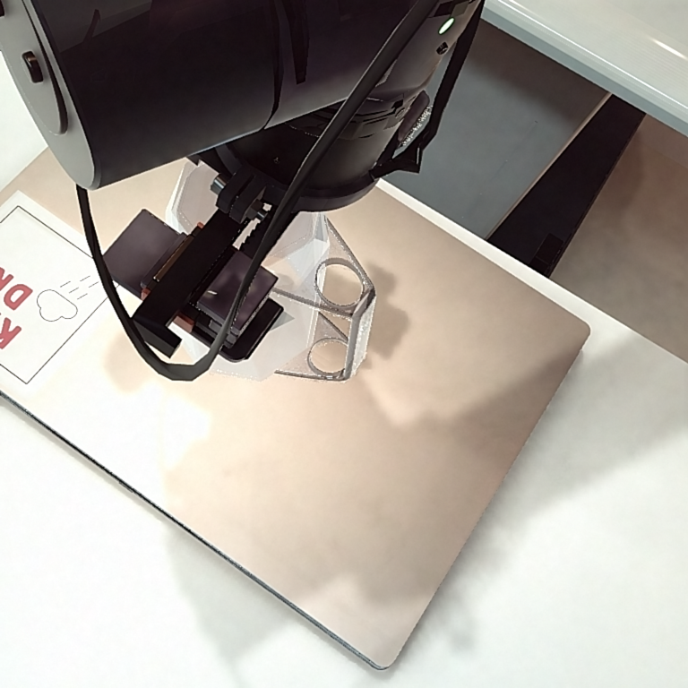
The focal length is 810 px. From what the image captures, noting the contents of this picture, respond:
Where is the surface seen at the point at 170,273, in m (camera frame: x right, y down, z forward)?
(-0.055, -0.022, 0.257)

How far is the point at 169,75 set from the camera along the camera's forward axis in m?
0.156

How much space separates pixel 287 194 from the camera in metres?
0.141

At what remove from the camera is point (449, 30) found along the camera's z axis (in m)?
0.194

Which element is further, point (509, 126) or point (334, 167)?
point (509, 126)

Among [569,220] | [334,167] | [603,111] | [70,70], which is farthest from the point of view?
[603,111]

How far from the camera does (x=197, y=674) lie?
39.9cm

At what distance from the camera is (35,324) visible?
0.432 m

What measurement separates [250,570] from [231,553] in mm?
13

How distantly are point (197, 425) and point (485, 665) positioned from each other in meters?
0.195

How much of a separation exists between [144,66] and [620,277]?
1352mm

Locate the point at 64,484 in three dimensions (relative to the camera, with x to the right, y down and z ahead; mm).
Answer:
(-147, 74, 425)

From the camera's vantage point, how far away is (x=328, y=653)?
16.15 inches

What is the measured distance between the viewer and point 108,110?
153 millimetres

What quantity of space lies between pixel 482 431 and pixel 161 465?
172mm

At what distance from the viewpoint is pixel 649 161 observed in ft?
4.924

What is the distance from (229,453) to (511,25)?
1.317 ft

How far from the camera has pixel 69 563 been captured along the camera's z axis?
41.1 cm

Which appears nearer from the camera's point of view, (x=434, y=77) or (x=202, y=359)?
(x=202, y=359)

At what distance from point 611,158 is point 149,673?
45.78 inches

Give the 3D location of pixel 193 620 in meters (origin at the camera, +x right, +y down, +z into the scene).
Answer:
(-0.076, 0.140, 0.408)

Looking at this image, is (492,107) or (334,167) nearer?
(334,167)

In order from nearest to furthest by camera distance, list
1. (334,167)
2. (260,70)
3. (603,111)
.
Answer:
(260,70)
(334,167)
(603,111)
